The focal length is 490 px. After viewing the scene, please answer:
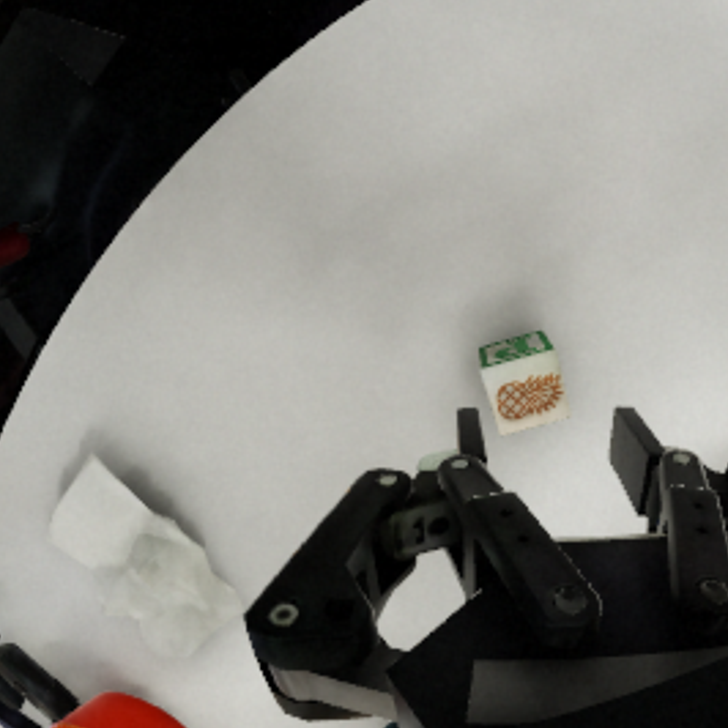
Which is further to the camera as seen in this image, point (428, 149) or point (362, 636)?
point (428, 149)

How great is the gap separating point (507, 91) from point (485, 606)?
18.3cm

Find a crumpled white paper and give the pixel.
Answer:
(110, 524)

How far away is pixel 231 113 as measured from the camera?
0.633 ft

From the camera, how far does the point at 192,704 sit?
341 millimetres

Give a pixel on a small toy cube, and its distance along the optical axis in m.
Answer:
(521,370), 0.175 m

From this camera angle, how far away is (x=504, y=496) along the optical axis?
0.310ft

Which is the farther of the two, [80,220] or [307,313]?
[80,220]

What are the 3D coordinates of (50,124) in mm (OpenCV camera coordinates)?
(-798, -636, 989)

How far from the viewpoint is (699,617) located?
5.6 centimetres

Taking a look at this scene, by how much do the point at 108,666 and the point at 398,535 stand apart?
40.2 centimetres

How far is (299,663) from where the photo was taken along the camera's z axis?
0.237 feet

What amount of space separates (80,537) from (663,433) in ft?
1.129

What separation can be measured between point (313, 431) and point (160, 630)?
0.684ft

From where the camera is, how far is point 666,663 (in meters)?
0.053

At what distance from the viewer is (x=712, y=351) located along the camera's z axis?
18.4cm

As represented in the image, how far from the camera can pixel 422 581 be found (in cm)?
25.1

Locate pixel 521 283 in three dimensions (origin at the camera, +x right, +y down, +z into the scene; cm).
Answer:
(6.3, -3.5, 19.4)

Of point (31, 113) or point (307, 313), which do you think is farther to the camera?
point (31, 113)
